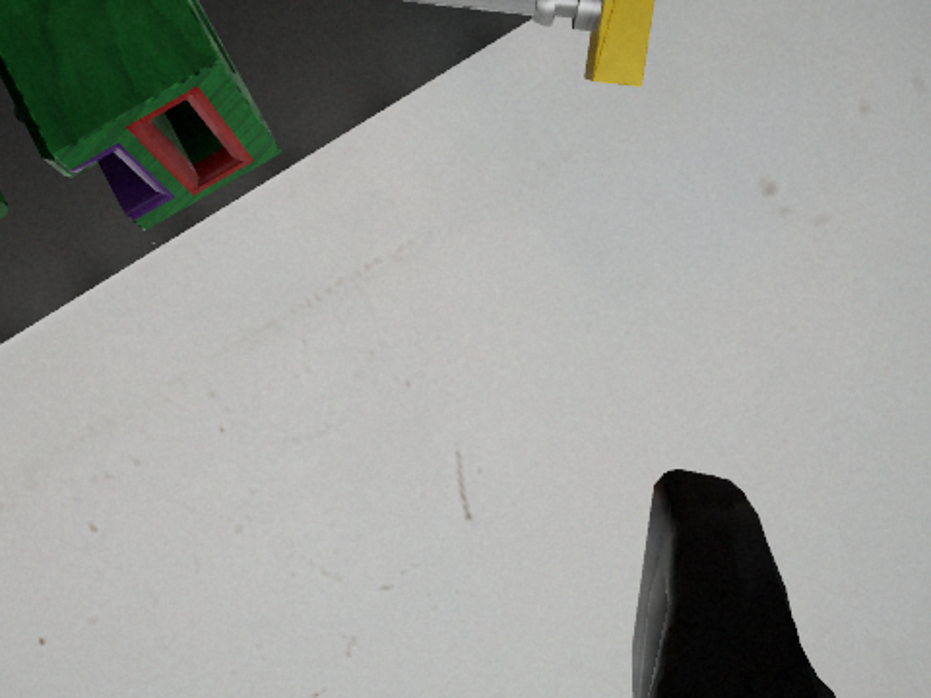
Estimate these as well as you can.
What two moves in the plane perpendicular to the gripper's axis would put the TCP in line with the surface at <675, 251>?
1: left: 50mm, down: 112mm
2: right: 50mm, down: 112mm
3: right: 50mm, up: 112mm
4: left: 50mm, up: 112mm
2
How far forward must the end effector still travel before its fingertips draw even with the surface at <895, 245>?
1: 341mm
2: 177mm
1
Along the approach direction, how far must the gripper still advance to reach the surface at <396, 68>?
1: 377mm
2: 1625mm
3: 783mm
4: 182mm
1
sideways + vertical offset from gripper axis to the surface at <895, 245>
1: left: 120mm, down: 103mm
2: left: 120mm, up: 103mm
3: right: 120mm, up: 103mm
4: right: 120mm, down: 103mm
4
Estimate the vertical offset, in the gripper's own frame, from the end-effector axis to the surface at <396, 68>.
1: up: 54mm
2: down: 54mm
2
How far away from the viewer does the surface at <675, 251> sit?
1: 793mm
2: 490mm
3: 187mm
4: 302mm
2
